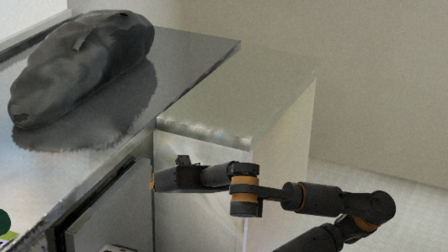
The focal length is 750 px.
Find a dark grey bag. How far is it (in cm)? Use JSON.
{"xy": [94, 39], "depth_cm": 236.5}
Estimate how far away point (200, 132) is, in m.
2.304
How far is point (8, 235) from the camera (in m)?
1.752
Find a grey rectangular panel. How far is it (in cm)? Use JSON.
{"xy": [122, 198], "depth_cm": 217.2}
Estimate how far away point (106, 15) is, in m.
2.425
